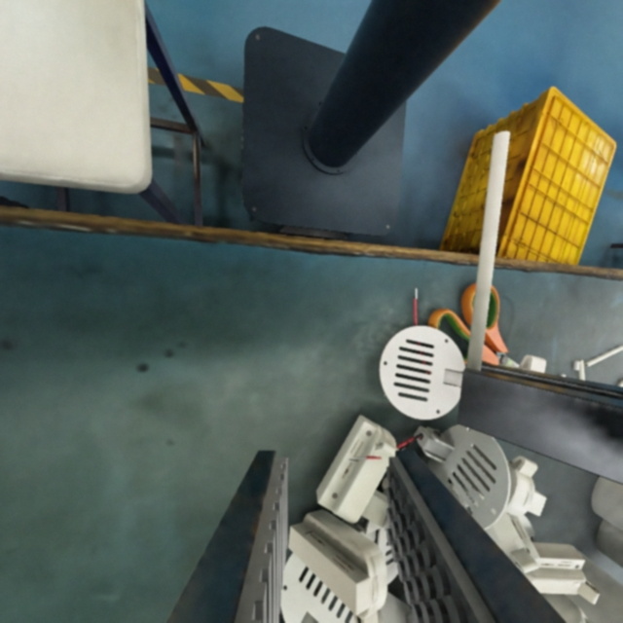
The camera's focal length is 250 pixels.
(1) Measure the white fixture at [467, 448] to point [141, 35], straight line.
A: 0.390 m
B: 0.657 m
Solution: B: 0.657 m
(2) Determine whether the white fixture at [467, 448] is positioned farther from the camera than the white rod at [499, 167].
A: Yes
B: No
Solution: A: Yes
(3) whats closer to the camera point [141, 35] or point [464, 546]
A: point [464, 546]
B: point [141, 35]
Solution: A: point [464, 546]
(4) Depth to point [144, 136], please.
A: 0.364 m
B: 0.207 m
Solution: A: 0.364 m
(5) I'd like to know which is nearer the camera: point [37, 81] or point [219, 199].
A: point [37, 81]
B: point [219, 199]
Solution: A: point [37, 81]
(6) Checking: how far is point [464, 546] from the white rod at [499, 167]?
A: 0.047 m
B: 0.029 m
C: 0.075 m
D: 0.120 m
Solution: D: 0.120 m
(7) Tell me how far into the scene point [17, 135] sits, measured from the camera.
A: 0.194 m
B: 0.318 m
Solution: B: 0.318 m
